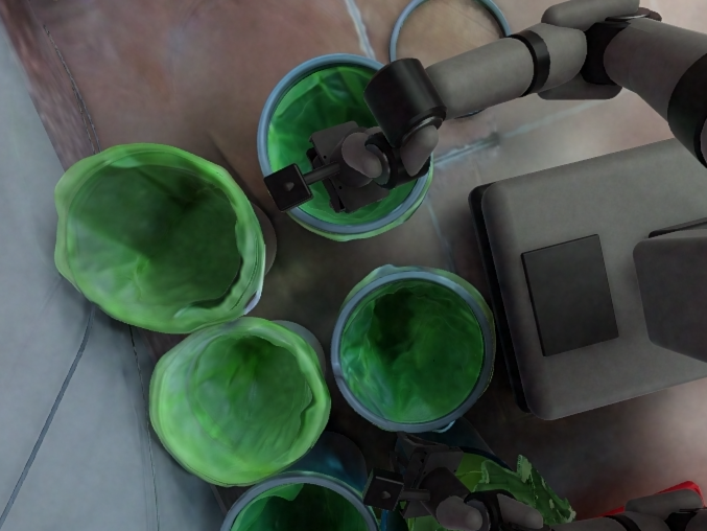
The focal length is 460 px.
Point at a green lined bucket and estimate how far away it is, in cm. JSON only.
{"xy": [264, 420], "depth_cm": 91.7}
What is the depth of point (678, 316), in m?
0.628
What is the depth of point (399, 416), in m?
0.770
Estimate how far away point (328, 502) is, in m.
1.006
